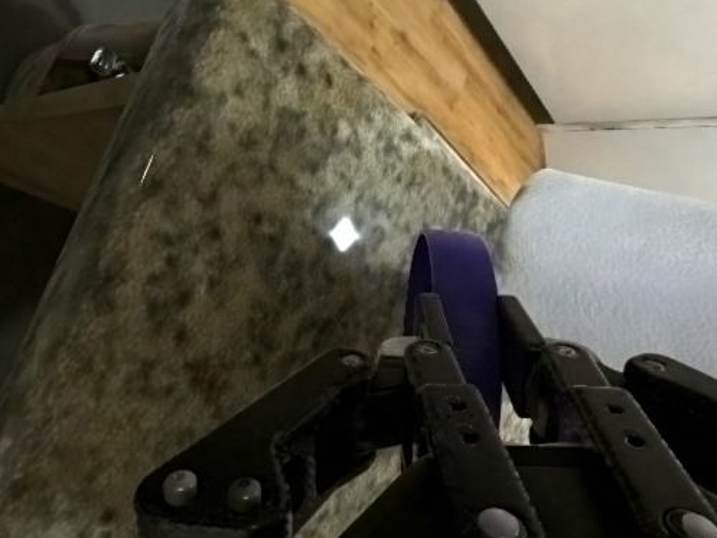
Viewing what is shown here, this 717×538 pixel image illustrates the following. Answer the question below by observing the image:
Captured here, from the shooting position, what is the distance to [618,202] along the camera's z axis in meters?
0.339

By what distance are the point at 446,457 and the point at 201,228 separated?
145 mm

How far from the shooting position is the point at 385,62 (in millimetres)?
1637

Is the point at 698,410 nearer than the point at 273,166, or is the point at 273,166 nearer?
the point at 698,410

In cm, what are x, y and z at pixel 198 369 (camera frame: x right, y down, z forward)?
(-6.1, 3.8, 20.8)

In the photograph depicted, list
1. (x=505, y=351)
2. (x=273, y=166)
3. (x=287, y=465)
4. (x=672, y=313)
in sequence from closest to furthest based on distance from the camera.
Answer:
(x=287, y=465)
(x=505, y=351)
(x=273, y=166)
(x=672, y=313)

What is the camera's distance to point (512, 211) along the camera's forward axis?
0.367 m

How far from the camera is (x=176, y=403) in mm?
204

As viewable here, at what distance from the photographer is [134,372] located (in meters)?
0.190

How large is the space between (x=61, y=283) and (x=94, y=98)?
0.162 metres

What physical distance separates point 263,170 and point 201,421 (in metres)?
0.103

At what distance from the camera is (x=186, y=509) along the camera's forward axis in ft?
0.257

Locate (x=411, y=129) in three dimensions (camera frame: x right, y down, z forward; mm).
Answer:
(30, -78, 282)

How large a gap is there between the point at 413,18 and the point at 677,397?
181.6 centimetres

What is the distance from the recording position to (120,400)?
18.8cm

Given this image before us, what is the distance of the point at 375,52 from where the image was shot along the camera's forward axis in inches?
62.90

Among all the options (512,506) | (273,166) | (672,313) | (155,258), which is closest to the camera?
(512,506)

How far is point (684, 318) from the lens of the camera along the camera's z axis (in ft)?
0.950

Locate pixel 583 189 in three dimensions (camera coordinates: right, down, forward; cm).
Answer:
(16.0, -5.7, 36.0)

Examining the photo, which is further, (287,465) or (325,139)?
(325,139)

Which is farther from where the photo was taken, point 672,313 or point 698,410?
point 672,313

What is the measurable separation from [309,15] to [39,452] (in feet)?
4.706

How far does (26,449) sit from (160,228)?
81mm
